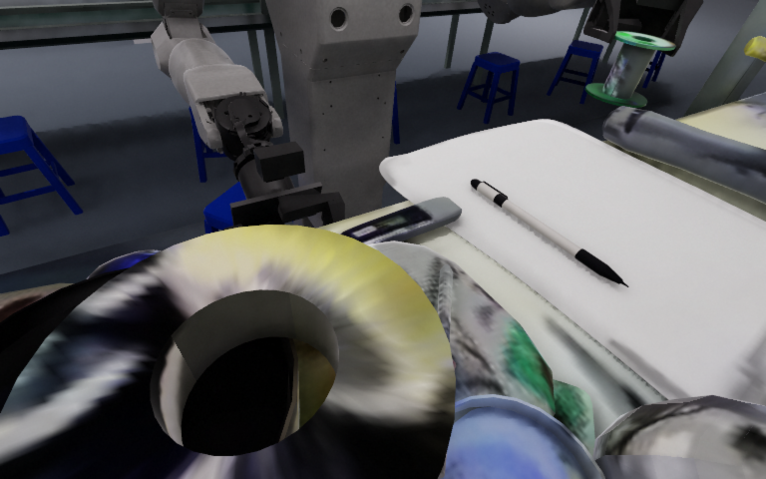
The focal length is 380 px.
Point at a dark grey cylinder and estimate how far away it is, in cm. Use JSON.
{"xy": [655, 134], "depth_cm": 41.1}
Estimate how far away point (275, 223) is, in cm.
45.4
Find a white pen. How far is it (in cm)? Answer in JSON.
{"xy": [496, 195], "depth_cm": 35.0}
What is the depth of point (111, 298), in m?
0.124
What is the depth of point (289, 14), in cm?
65.3
